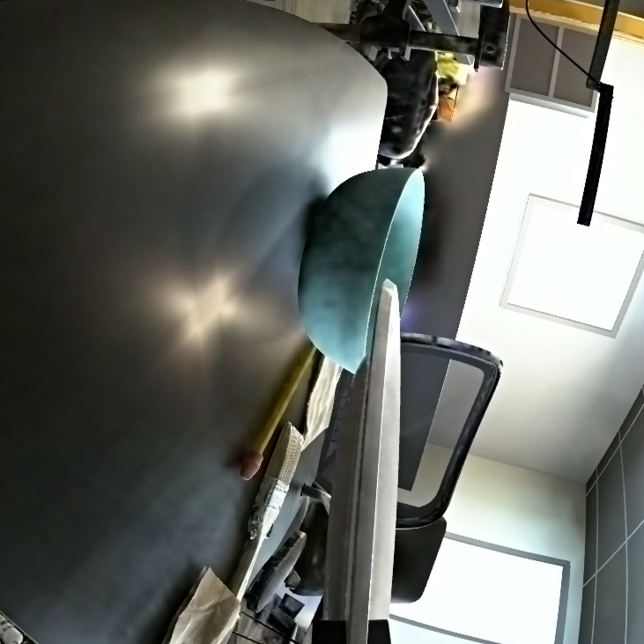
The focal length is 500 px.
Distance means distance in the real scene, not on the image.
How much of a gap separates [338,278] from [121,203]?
0.567 ft

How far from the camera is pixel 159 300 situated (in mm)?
213

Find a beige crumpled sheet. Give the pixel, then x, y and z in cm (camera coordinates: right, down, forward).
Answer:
(210, 625), at (-9.0, 24.0, 33.7)

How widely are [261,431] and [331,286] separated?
0.138 meters

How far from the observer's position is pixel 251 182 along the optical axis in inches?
10.37

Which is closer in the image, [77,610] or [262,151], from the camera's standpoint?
[77,610]

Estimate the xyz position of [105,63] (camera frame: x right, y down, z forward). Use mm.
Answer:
(-73, -85, 139)

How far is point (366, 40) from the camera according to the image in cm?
39.2

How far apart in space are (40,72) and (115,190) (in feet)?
0.184

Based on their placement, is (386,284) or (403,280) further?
(403,280)

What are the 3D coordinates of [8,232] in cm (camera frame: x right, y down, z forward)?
(-9.4, -2.6, 12.6)

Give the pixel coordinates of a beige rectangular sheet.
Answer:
(322, 411)

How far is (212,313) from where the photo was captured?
0.866 ft

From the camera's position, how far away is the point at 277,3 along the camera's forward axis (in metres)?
1.450

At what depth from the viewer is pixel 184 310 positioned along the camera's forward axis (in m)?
0.236

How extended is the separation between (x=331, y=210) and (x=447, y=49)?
0.193 meters

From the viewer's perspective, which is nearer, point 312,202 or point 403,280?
point 312,202

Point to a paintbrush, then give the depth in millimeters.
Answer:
[267,505], 409 millimeters

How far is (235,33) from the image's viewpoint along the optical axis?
201 millimetres

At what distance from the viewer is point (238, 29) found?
20.2 centimetres
